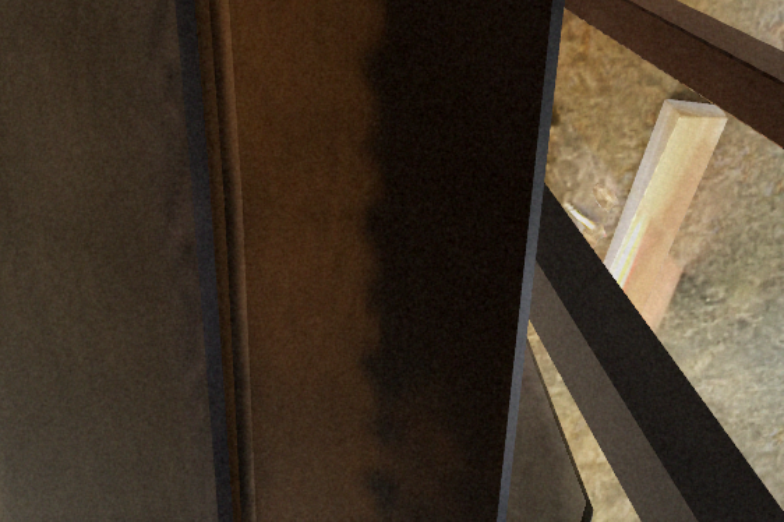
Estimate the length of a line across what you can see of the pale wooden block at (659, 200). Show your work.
Real span ≈ 6.8 cm
Endpoints: (631, 188), (686, 213)
Span in the image = √((686 − 631)² + (213 − 188)²) = 60 px
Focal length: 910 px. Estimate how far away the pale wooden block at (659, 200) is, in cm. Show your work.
Distance from the camera = focal length × real span / span in the image = 910 × 6.8 / 60 = 103.1 cm
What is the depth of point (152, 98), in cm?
4.7
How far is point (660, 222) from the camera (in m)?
1.058
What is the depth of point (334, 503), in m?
0.062
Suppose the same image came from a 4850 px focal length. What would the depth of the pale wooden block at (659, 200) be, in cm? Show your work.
Distance from the camera = focal length × real span / span in the image = 4850 × 6.8 / 60 = 549.7 cm
